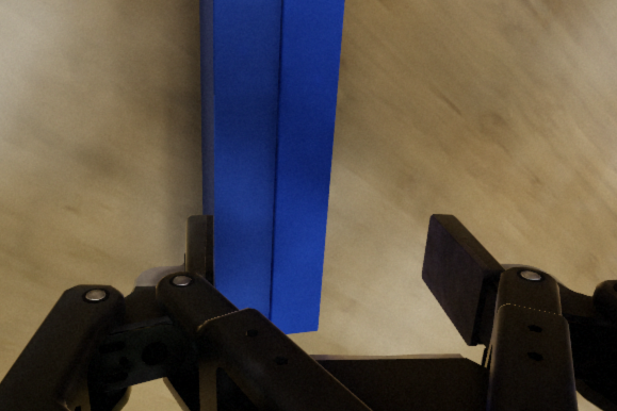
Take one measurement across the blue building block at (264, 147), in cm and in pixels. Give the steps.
Actual span: about 4.6 cm
Endpoints: (201, 146), (332, 150)
Span in the image = sqrt((332 - 201)^2 + (150 - 146)^2) = 131 px
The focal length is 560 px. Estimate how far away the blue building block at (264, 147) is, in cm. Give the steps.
Distance = focal length * actual span / span in the image = 560 * 4.6 / 131 = 19.7 cm
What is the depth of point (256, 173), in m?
0.185
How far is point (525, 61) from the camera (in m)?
0.244
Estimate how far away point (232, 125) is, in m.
0.177
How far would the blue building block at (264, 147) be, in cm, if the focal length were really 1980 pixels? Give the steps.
Distance = focal length * actual span / span in the image = 1980 * 4.6 / 131 = 69.5 cm
